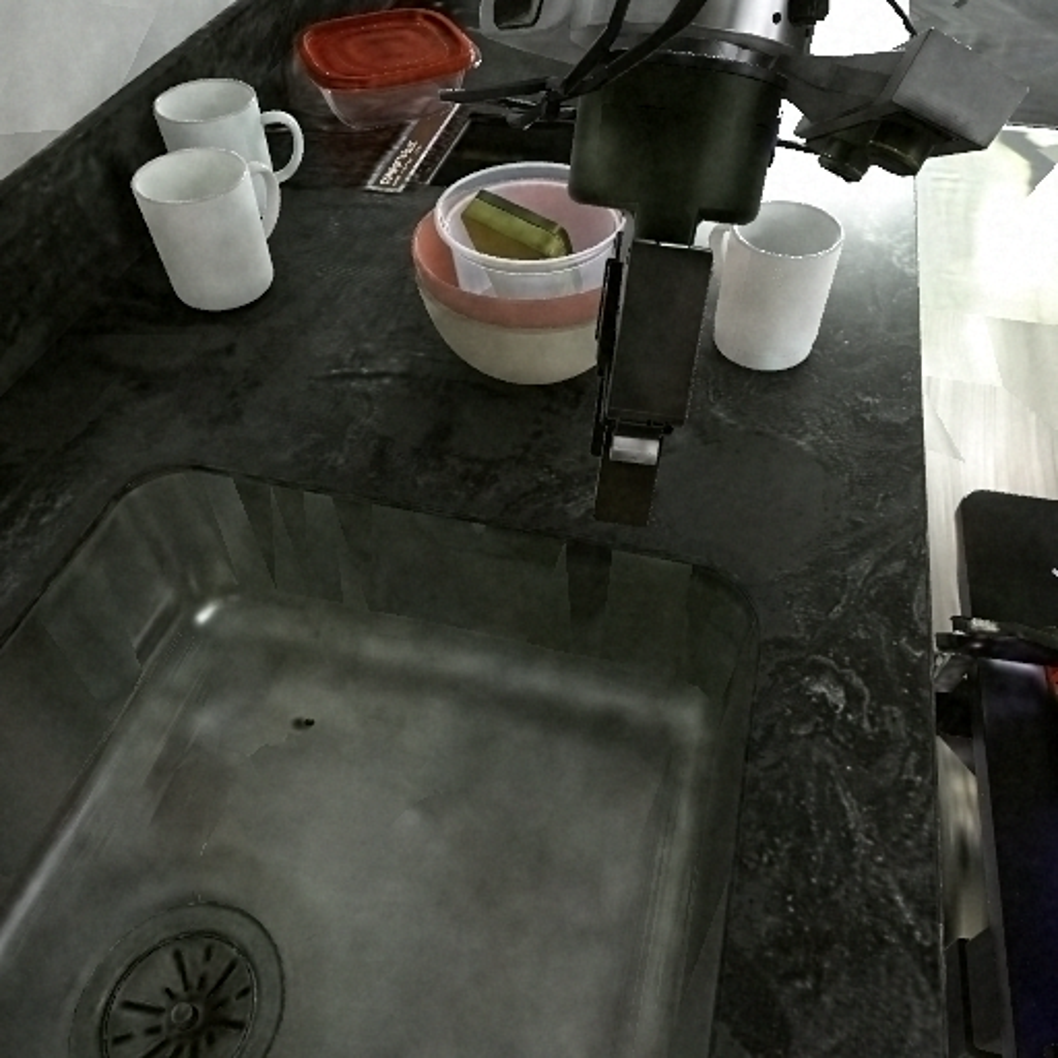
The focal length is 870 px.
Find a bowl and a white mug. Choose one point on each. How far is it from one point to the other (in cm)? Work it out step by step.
Bowl: pixel (437, 263), depth ≈ 56.9 cm
White mug: pixel (201, 226), depth ≈ 58.7 cm
Gap across the image ≈ 16.5 cm
Depth gap = 58.7 − 56.9 = 1.8 cm
Straight-line distance = √(gap across the image² + depth gap²) = √(16.5² + 1.8²) = 16.6 cm
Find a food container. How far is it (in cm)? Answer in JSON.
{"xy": [383, 108], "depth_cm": 80.6}
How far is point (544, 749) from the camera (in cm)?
56.8
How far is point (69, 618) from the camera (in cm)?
50.4
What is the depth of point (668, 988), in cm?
46.5
